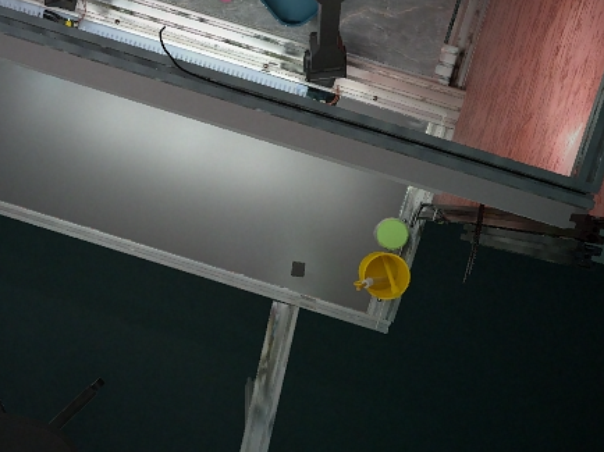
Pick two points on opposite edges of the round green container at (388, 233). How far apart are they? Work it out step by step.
Actual span ≈ 7.4 cm
Edge pixels: (374, 233), (408, 233)
Apparent span = 408 - 374 = 34 px
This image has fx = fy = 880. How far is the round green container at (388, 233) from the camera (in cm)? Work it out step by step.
Depth = focal length × actual span / apparent span = 880 × 7.4 / 34 = 191.5 cm
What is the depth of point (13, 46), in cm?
112.0
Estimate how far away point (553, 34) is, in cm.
144.0
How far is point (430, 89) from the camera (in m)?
1.978
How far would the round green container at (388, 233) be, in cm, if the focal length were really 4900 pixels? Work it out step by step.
Depth = focal length × actual span / apparent span = 4900 × 7.4 / 34 = 1066.5 cm
